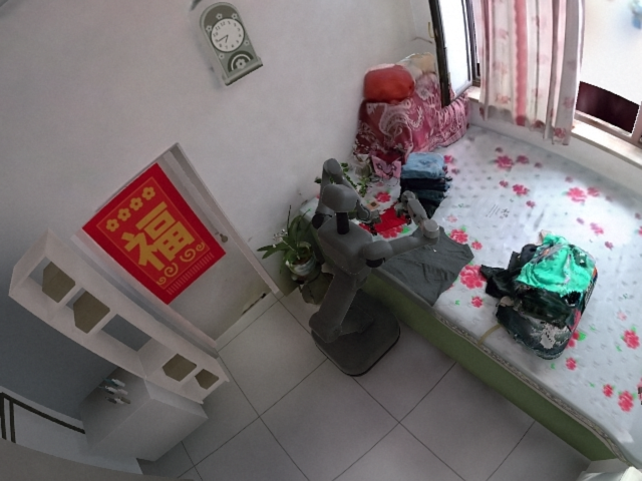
In this image, the depth of the long-leaved plant located at (302, 262) is roughly 256 cm.
Comparing the spot at (452, 256) with the beige pillow located at (422, 71), the object at greater depth is the beige pillow located at (422, 71).
The distance from the beige pillow located at (422, 71) to the spot at (437, 126) is 50 cm.
Of the pair the spot at (358, 251) and the red pillow located at (378, 89), the one farther out is the red pillow located at (378, 89).
Measured from the camera, the green garment located at (562, 261) is 142 cm away.
